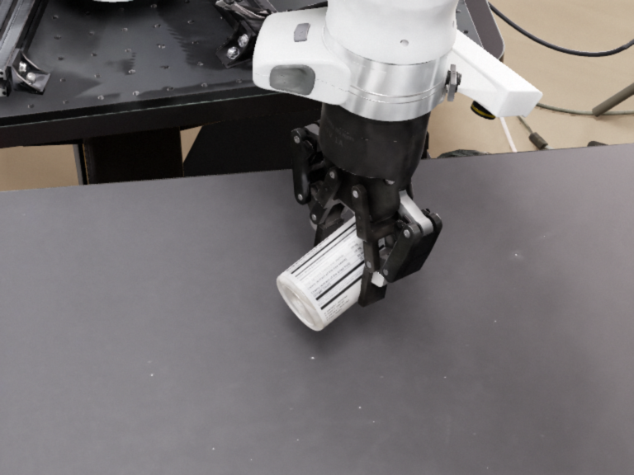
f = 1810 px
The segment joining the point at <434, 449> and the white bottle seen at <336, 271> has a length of 15 cm.
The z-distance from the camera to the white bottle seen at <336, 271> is 130 cm.
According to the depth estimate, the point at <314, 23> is 122 cm from the camera.
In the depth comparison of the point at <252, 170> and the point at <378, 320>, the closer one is the point at <378, 320>.
